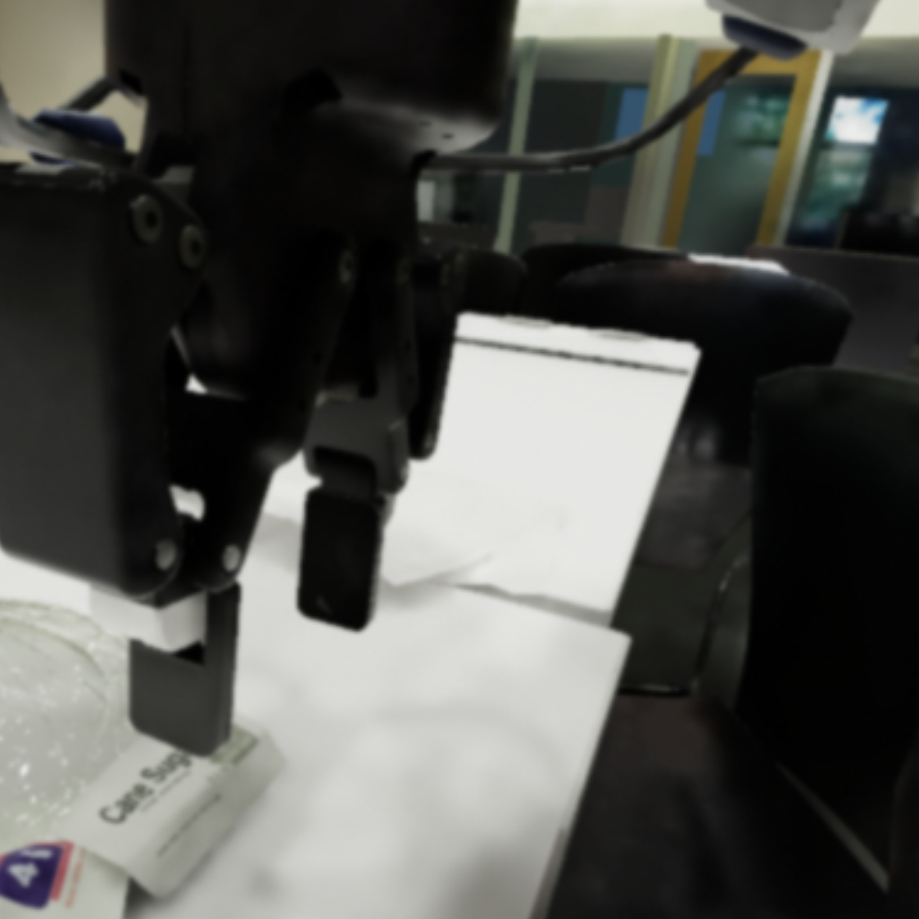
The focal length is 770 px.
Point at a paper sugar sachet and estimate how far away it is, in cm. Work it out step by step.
Pixel: (175, 807)
Edge pixels: (128, 751), (220, 837)
Apparent size = sqrt((220 - 128)^2 + (837 - 751)^2) = 126 px
Physical size ≈ 3.2 cm
Distance from the camera = focal length * physical size / apparent size = 770 * 3.2 / 126 = 19.6 cm
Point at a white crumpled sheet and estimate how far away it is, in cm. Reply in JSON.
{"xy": [487, 524], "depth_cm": 37.1}
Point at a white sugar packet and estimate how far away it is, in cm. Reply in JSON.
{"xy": [74, 910], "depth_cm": 15.8}
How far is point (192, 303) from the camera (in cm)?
13.7
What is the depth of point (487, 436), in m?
0.525
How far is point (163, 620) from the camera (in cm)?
13.1
